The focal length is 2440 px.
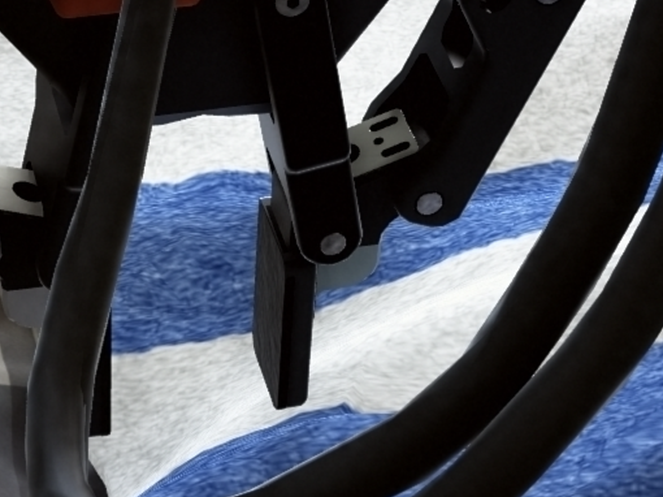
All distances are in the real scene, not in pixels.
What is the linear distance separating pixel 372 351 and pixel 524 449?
0.319m

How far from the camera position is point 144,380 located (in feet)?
1.666

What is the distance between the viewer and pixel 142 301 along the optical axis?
1.710ft

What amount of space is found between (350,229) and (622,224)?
0.260 m

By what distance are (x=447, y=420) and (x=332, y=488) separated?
1.2 cm

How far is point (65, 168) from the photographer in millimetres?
417

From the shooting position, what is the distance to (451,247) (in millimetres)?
522

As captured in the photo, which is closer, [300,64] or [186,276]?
[300,64]

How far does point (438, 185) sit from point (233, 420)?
7.6cm

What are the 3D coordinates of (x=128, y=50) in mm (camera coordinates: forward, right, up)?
(266, -22, 22)

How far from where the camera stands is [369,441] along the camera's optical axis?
0.194 m

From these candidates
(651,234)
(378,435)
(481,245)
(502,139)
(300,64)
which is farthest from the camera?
(481,245)

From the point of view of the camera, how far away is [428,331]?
49.7cm

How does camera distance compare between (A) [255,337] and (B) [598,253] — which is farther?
(A) [255,337]

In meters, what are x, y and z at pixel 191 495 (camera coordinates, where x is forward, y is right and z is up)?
(0.469, -0.027, -0.047)

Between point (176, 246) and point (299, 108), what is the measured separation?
0.115m

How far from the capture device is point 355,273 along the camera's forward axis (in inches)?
18.05

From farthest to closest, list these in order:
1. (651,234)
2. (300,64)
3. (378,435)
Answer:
(300,64) > (378,435) > (651,234)

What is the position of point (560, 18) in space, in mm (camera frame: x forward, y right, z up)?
(426, 40, 40)

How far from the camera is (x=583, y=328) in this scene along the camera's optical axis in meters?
0.175

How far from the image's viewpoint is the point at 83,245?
0.822ft

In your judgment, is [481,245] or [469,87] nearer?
[469,87]

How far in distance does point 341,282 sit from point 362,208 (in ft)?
0.057
